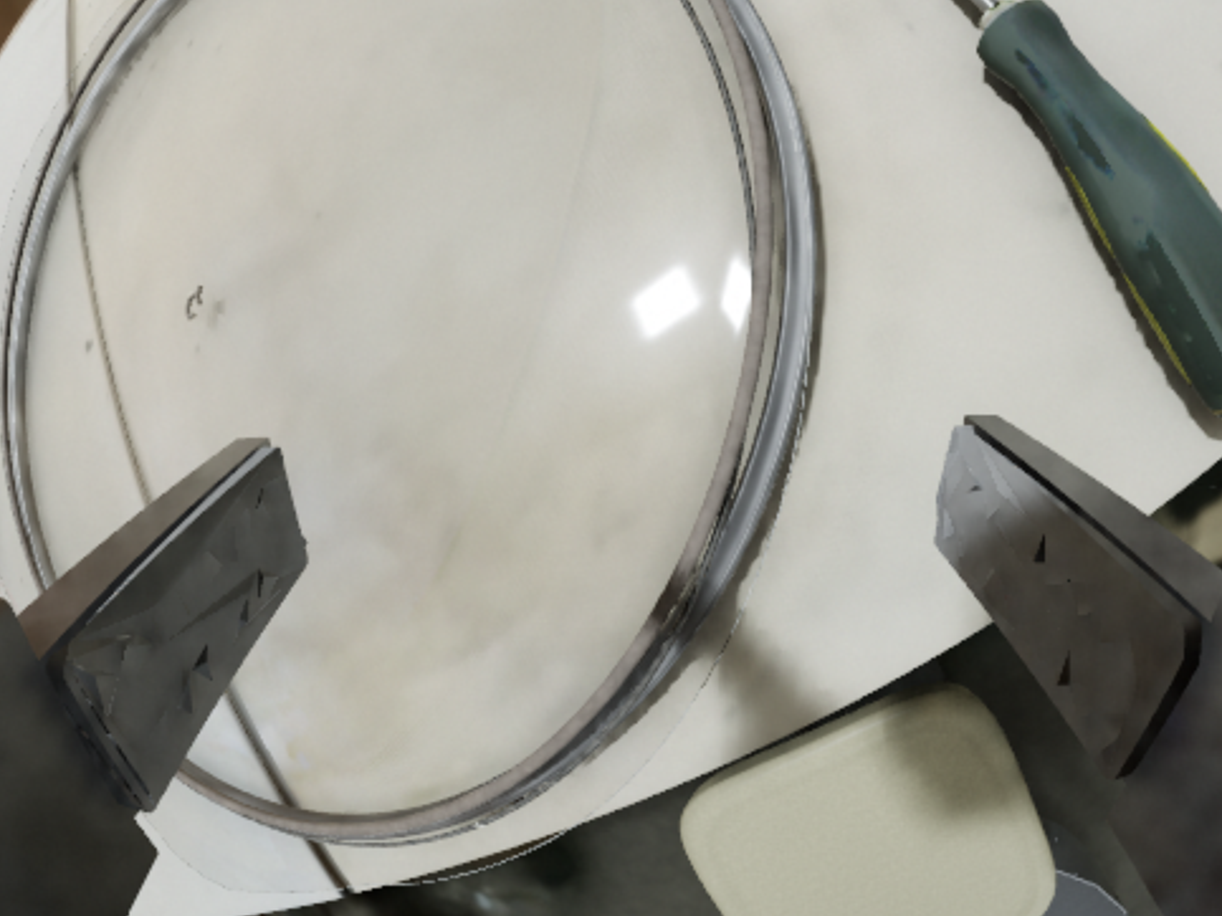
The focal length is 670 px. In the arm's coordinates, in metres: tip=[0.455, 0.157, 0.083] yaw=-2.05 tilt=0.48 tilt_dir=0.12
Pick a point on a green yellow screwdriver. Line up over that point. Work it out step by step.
Green yellow screwdriver: at (1137, 168)
Spot straight below the gripper: (722, 468)
Error right in the image ≈ 0.102 m
Error up in the image ≈ 0.066 m
Image right, in the arm's axes = (cos(yaw), sin(yaw)) = (cos(-2.05), sin(-2.05)) = (-0.461, -0.887)
Image up, in the arm's axes = (-sin(yaw), cos(yaw)) = (0.887, -0.461)
Move = error right × image right + error up × image up = 0.102 × (-0.461, -0.887) + 0.066 × (0.887, -0.461) = (0.012, -0.121) m
Goal = tip + move = (0.455, 0.157) + (0.012, -0.121) = (0.467, 0.036) m
Length of the move = √(0.012² + (-0.121)²) = 0.122 m
Lined up to begin with (within 0.02 m)? 0.122 ≥ 0.02, so no
